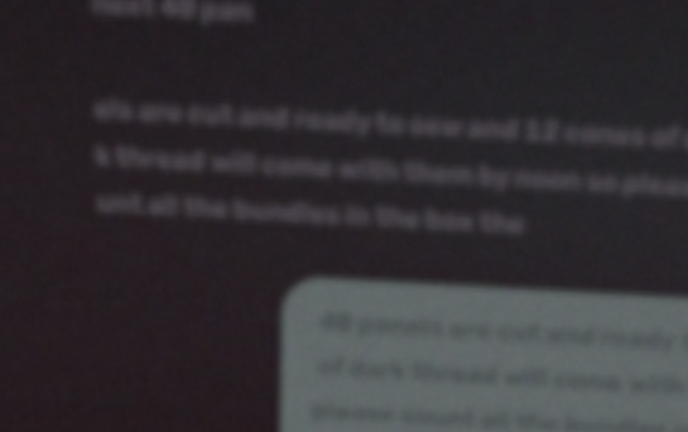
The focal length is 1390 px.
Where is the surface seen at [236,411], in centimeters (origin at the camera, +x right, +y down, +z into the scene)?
(-0.7, 1.3, 9.4)

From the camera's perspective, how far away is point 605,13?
84 millimetres

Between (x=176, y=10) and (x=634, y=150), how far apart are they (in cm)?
3.0

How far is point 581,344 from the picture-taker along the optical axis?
0.089 meters

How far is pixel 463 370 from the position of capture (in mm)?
91

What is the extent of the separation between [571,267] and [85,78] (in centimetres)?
3.3

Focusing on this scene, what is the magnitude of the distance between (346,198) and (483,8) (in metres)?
0.015

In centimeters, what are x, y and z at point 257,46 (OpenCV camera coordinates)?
(-0.5, -1.0, 8.7)

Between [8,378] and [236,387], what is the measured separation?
0.015 metres

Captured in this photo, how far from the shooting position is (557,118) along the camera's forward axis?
0.086 m

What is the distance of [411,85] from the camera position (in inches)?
3.41

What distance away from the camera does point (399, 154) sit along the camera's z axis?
0.088 m

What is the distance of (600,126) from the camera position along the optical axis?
0.085 meters

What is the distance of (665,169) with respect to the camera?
8.6 centimetres

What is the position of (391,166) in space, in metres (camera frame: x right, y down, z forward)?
(0.003, -0.003, 0.088)

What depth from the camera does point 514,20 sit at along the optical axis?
0.278ft
